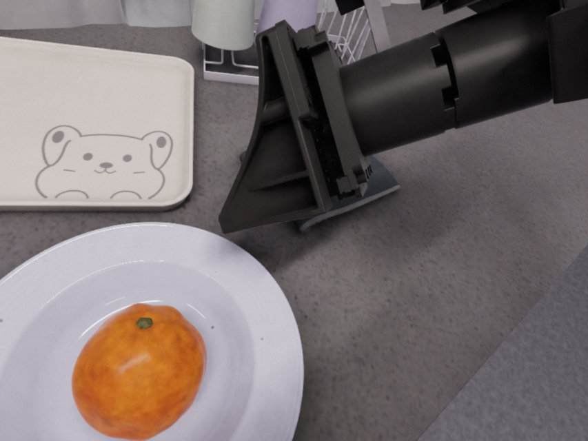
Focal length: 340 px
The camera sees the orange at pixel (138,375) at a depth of 18 cm.
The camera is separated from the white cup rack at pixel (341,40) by 63 cm.
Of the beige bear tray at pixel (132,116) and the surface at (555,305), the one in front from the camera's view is the beige bear tray at pixel (132,116).
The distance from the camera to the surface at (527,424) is 110 cm.
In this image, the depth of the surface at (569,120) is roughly 65 cm.
